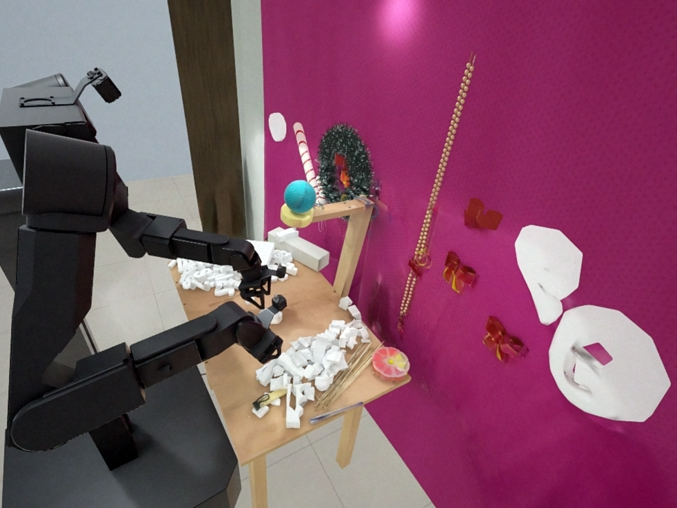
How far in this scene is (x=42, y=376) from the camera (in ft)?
1.790

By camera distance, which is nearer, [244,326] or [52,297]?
[52,297]

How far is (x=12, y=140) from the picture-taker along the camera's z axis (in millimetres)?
533

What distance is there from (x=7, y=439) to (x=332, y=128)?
1091 millimetres

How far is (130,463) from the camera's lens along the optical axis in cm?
112.6

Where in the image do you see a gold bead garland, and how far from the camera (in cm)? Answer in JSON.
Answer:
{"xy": [413, 265], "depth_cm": 107.7}

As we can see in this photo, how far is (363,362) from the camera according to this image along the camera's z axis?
3.417ft

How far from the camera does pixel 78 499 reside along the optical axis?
3.395ft

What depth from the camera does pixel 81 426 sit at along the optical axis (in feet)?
1.804

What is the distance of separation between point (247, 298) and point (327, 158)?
0.570 meters

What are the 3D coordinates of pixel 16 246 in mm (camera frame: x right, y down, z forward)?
(-595, -14, 659)

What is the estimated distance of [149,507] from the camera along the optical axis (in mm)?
1037

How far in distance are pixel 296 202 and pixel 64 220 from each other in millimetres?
507

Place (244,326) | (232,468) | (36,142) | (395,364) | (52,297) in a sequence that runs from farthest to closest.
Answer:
1. (232,468)
2. (395,364)
3. (244,326)
4. (52,297)
5. (36,142)

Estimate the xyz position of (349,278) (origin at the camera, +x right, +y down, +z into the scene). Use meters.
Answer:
(0.035, 0.084, 1.234)

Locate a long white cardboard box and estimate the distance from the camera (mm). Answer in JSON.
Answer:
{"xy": [311, 251], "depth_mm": 1377}

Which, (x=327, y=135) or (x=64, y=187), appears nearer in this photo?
(x=64, y=187)

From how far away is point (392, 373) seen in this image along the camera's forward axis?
0.996 meters

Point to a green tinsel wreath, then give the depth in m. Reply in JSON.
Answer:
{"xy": [331, 154], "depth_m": 1.226}

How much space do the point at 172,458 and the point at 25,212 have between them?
0.974 metres
